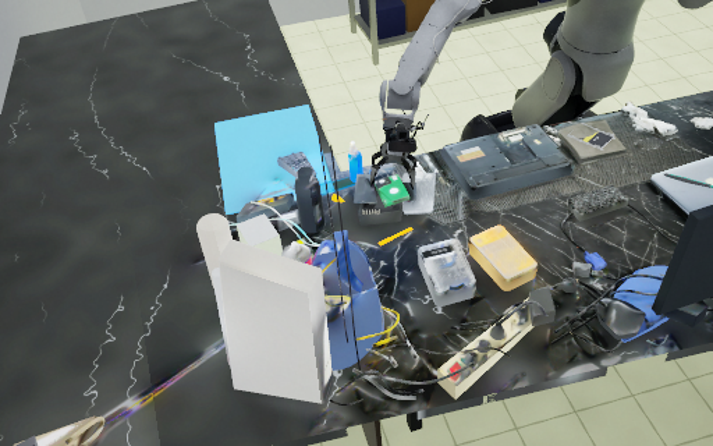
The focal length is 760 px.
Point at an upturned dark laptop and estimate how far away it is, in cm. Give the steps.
Position in the image: (532, 149)
Edge pixels: (453, 174), (559, 147)
Size in the image = √((559 - 453)² + (174 - 147)²) = 109 px
Actual size ≈ 30.4 cm
Depth = focal length · actual size / size in the image = 760 · 30.4 / 109 = 212.0 cm
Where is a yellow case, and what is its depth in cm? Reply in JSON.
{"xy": [490, 241], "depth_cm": 181.5}
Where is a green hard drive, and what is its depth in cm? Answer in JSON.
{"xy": [389, 186], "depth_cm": 197.5}
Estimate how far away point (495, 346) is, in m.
1.579
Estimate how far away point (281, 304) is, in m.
1.346
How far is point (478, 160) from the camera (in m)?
2.061
